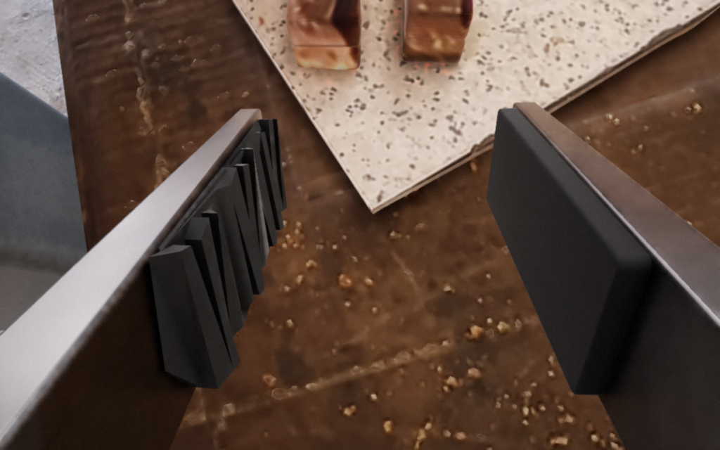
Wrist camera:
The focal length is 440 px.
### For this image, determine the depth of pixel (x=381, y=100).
Roughly 220mm

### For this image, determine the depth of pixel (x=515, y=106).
Roughly 79mm

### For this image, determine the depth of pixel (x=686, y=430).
Roughly 35mm

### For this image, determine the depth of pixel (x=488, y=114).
Roughly 217mm

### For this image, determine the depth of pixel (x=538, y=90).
Roughly 219mm

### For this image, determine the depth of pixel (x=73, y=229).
Roughly 328mm

